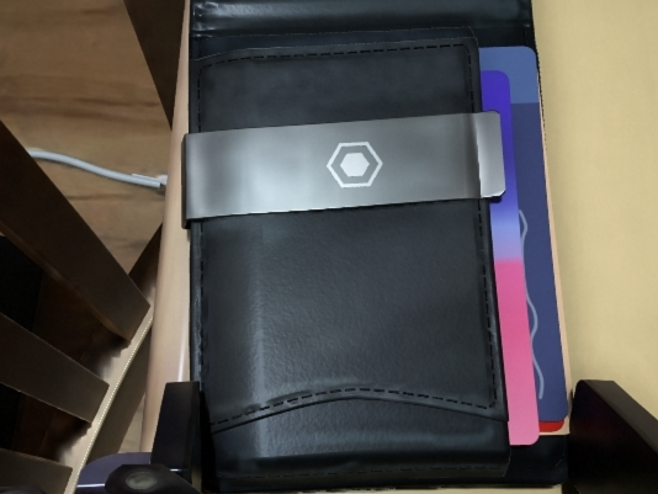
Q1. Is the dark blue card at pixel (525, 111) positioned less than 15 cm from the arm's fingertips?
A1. yes

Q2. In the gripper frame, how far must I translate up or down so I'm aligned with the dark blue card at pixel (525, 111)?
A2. up 6.0 cm

